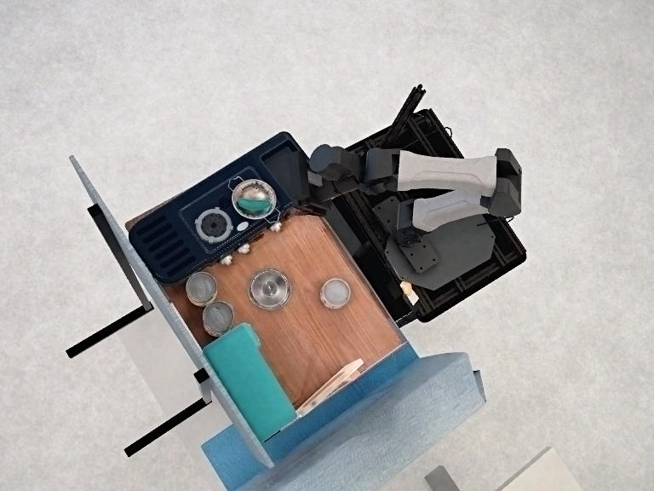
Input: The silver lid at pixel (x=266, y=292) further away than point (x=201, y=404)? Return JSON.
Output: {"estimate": false}
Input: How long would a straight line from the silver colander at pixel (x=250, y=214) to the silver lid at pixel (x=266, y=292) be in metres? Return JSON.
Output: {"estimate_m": 0.18}
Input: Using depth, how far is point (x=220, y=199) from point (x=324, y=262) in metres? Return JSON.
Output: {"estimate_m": 0.29}
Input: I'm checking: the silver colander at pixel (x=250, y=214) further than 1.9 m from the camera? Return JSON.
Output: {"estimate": false}
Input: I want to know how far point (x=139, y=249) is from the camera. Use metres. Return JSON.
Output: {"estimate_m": 1.38}
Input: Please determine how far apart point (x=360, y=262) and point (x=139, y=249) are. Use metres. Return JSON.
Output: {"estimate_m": 0.89}
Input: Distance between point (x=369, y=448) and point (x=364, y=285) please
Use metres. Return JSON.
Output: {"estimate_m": 0.38}
